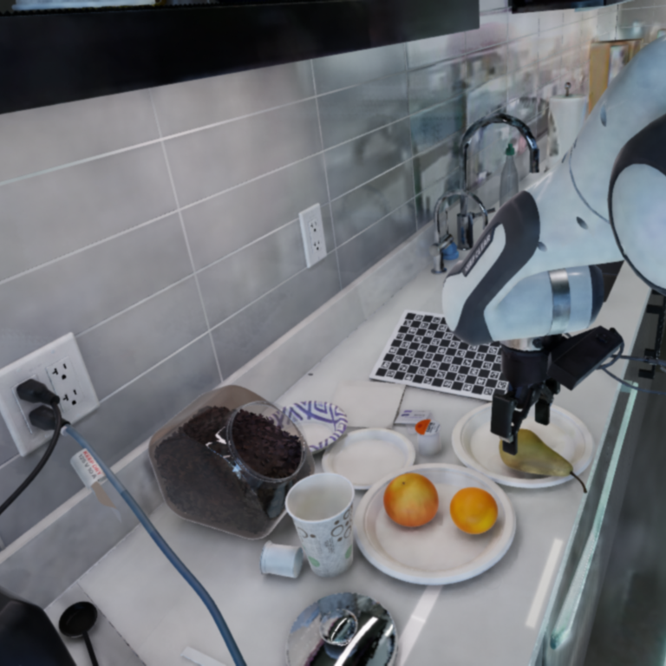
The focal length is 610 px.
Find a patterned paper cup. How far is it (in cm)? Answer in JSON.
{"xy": [327, 545], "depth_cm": 75.7}
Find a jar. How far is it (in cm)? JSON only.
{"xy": [231, 435], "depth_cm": 78.4}
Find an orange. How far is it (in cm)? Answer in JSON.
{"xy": [406, 489], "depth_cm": 84.6}
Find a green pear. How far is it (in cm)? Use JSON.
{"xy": [552, 462], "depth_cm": 88.6}
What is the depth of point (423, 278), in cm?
163.3
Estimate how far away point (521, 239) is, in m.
0.517
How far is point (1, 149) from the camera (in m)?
0.674
